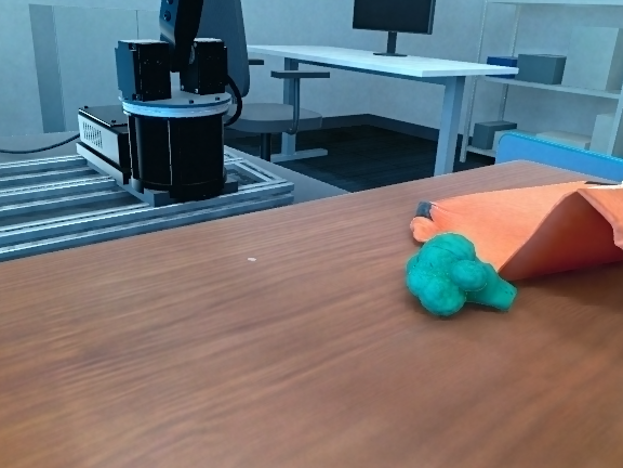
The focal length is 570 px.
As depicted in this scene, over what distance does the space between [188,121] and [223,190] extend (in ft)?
0.26

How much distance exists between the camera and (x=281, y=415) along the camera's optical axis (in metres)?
0.21

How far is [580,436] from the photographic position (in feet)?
0.68

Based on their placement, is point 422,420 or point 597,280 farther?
point 597,280

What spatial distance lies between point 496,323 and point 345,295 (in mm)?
78

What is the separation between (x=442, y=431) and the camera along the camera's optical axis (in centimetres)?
20.6

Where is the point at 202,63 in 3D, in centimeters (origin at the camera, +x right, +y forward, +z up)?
(-9.7, 51.3, 15.3)

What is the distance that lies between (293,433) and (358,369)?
0.159 feet

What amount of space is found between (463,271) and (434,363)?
5.0 cm

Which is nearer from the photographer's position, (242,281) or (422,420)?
(422,420)

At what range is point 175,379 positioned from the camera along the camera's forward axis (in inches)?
8.99

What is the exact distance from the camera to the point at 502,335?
0.27m

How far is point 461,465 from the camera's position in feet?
0.63

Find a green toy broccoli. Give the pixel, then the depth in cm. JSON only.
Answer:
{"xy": [436, 282], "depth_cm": 28.0}

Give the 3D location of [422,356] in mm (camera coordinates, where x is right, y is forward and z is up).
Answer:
(49, 252, -54)

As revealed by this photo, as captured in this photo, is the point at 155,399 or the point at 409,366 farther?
the point at 409,366

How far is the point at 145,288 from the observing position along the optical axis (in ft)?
0.99

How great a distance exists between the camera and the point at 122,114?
59.4 cm
